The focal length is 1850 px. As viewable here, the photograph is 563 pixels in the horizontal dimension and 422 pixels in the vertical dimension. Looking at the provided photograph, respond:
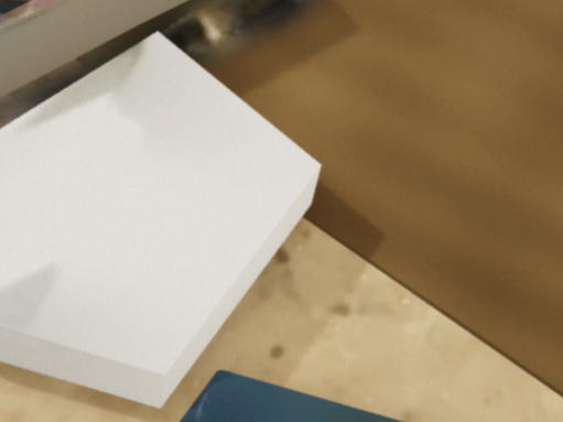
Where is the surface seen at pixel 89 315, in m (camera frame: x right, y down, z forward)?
(-0.064, 0.035, 0.617)

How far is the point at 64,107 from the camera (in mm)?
652

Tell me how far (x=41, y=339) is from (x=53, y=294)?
0.65 inches

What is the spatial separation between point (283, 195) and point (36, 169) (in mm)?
86

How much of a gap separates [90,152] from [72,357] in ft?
0.244

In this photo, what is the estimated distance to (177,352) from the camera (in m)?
0.614

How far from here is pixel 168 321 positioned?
61.9 cm

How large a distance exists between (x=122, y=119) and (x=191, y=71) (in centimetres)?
3.2

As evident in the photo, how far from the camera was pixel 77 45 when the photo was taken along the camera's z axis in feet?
2.267

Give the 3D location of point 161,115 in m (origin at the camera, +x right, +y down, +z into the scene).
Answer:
(-0.042, -0.034, 0.655)

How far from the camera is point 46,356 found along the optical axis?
0.623 m

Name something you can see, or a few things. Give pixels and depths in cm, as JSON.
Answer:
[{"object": "white box", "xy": [186, 217], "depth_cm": 63.8}]

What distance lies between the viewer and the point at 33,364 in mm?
632

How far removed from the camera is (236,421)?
0.614 metres

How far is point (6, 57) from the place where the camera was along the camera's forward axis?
66.2cm
